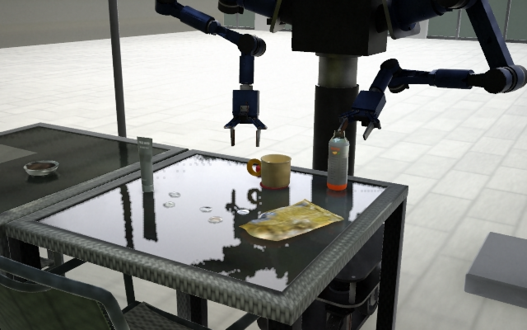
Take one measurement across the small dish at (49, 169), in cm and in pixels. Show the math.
Real span ≈ 9.7 cm
Edge pixels: (24, 168), (56, 168)
Span in pixels = 56 - 24 = 32 px
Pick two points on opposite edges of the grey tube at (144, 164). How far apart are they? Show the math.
Real span ≈ 14.0 cm
Edge pixels: (144, 137), (145, 185)
Span in pixels = √((145 - 144)² + (185 - 137)²) = 48 px
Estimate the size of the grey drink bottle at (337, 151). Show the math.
Real span ≈ 17.8 cm
Edge pixels: (336, 190), (339, 129)
Span in pixels = √((339 - 336)² + (190 - 129)²) = 61 px
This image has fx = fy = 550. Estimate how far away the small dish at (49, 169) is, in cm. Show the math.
Depth = focal length × real span / span in pixels = 550 × 9.7 / 32 = 166.7 cm
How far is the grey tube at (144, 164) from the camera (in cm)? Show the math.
Depth = focal length × real span / span in pixels = 550 × 14.0 / 48 = 160.4 cm
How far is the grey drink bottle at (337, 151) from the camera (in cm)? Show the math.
Depth = focal length × real span / span in pixels = 550 × 17.8 / 61 = 160.5 cm
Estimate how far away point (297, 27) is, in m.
1.93
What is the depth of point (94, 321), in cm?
88.1
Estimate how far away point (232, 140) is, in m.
1.79
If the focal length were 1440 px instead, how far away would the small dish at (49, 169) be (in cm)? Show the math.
Depth = focal length × real span / span in pixels = 1440 × 9.7 / 32 = 436.5 cm
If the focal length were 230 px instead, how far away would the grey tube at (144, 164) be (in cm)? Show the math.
Depth = focal length × real span / span in pixels = 230 × 14.0 / 48 = 67.1 cm
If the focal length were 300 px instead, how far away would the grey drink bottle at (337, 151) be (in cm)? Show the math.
Depth = focal length × real span / span in pixels = 300 × 17.8 / 61 = 87.5 cm
